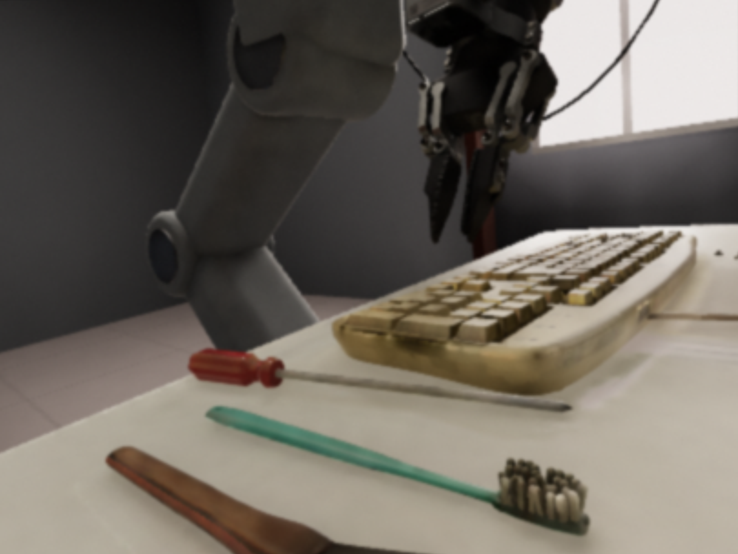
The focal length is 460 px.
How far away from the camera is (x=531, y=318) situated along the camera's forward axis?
25.2cm

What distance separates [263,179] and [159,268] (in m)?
0.291

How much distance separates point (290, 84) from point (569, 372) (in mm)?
460

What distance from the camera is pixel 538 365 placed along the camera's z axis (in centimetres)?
20.1

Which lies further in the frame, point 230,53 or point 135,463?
point 230,53

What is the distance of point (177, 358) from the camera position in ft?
6.650

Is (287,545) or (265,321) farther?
(265,321)

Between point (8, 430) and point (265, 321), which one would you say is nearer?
point (265, 321)

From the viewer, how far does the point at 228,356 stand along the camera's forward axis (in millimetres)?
257

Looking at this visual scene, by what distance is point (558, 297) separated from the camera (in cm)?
28.3

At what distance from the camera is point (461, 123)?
12.40 inches

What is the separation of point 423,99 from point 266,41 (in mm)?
308

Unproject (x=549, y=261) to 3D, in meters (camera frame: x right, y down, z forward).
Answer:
(0.156, -0.015, 0.399)

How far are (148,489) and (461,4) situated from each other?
28.2 cm

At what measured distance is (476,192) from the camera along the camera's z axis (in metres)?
0.277

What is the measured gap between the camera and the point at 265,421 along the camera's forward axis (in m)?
0.201

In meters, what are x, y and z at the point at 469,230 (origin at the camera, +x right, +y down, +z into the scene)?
(0.060, -0.029, 0.277)

